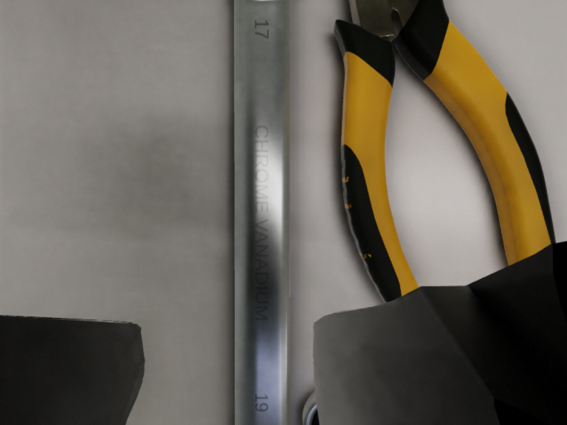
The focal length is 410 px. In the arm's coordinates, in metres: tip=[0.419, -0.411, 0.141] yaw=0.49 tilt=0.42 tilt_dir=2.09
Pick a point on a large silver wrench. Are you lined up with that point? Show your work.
Large silver wrench: pixel (269, 307)
Where the gripper would land: (247, 271)
Gap right in the picture ~ 0.006 m
Gap up in the picture ~ -0.011 m
Picture right, in the arm's axes = (cos(yaw), sin(yaw)) = (cos(0.49), sin(0.49)) = (0.882, 0.471)
Picture up, in the arm's axes = (-sin(yaw), cos(yaw)) = (-0.471, 0.882)
Move = gap right * picture right + gap up * picture up = 0.006 * (0.882, 0.471) + (-0.011) * (-0.471, 0.882) = (0.010, -0.007) m
Goal = tip + move = (0.419, -0.411) + (0.010, -0.007) = (0.429, -0.418) m
Length of the move = sqrt(0.010**2 + (-0.007)**2) = 0.012 m
Lined up (within 0.02 m)? 0.012 < 0.02, so yes
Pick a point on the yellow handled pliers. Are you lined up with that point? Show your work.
Yellow handled pliers: pixel (504, 123)
Where the gripper would land: (247, 271)
Gap right in the picture ~ 0.076 m
Gap up in the picture ~ 0.045 m
Picture right, in the arm's axes = (cos(yaw), sin(yaw)) = (cos(0.49), sin(0.49)) = (0.882, 0.471)
Picture up, in the arm's axes = (-sin(yaw), cos(yaw)) = (-0.471, 0.882)
Move = gap right * picture right + gap up * picture up = 0.076 * (0.882, 0.471) + 0.045 * (-0.471, 0.882) = (0.046, 0.075) m
Goal = tip + move = (0.419, -0.411) + (0.046, 0.075) = (0.465, -0.336) m
Length of the move = sqrt(0.046**2 + 0.075**2) = 0.088 m
Lined up (within 0.02 m)? 0.088 >= 0.02, so no
